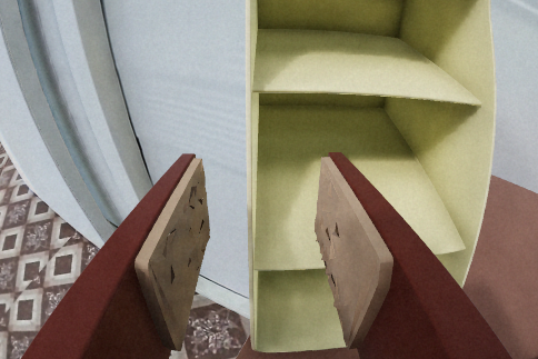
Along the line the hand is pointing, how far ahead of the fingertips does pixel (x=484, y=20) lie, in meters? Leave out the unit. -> 0.019
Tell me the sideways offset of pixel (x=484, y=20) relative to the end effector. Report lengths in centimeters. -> right: 8.2
